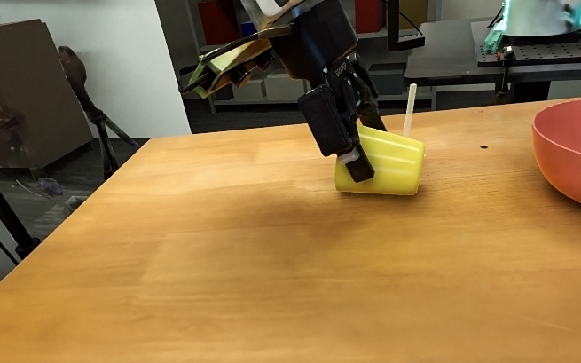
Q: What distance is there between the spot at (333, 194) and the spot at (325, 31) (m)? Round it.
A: 0.18
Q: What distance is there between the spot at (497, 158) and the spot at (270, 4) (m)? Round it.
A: 0.32
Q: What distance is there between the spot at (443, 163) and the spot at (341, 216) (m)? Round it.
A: 0.16
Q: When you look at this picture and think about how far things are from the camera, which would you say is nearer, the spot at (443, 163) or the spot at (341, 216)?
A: spot at (341, 216)
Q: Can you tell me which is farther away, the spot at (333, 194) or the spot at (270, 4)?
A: spot at (333, 194)
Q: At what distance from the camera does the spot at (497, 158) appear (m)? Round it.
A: 0.45
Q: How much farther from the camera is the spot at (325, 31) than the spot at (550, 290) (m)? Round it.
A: 0.06
